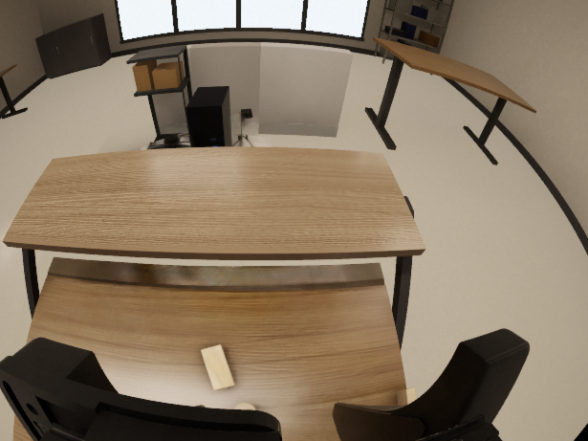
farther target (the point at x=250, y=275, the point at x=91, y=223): the point at x=250, y=275
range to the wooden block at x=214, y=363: 0.312 metres
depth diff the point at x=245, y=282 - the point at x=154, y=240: 0.124 metres
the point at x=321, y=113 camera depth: 1.840 metres
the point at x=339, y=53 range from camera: 1.483 metres
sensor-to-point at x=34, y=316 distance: 0.293 metres
